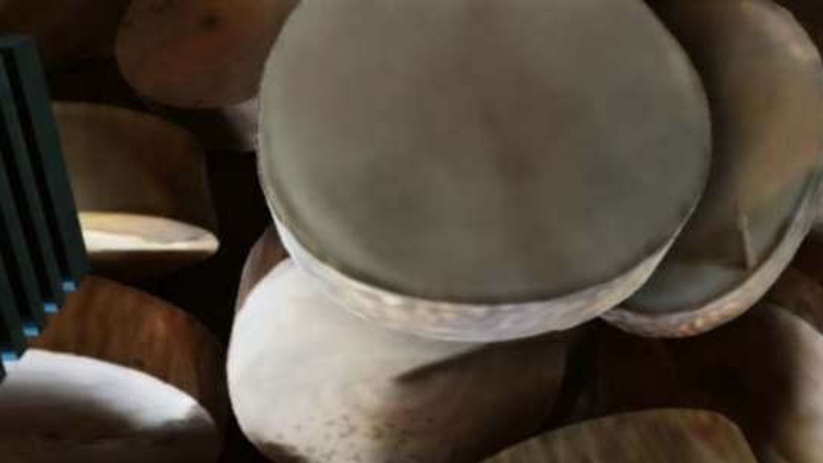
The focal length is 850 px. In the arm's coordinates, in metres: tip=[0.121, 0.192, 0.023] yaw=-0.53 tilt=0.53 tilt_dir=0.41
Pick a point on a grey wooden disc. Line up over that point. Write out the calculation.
Grey wooden disc: pixel (466, 211)
Where the gripper would land: (373, 174)
Error right in the image ~ 0.013 m
Error up in the image ~ -0.006 m
Image right, in the arm's axes = (cos(yaw), sin(yaw)) = (cos(-0.53), sin(-0.53)) = (0.863, -0.506)
Image up, in the arm's axes = (-sin(yaw), cos(yaw)) = (0.506, 0.863)
Move = error right * image right + error up * image up = 0.013 * (0.863, -0.506) + (-0.006) * (0.506, 0.863) = (0.008, -0.012) m
Goal = tip + move = (0.121, 0.192) + (0.008, -0.012) = (0.129, 0.180) m
Distance to move = sqrt(0.008**2 + (-0.012)**2) = 0.014 m
Lined up before the move (within 0.02 m)? 0.014 < 0.02, so yes
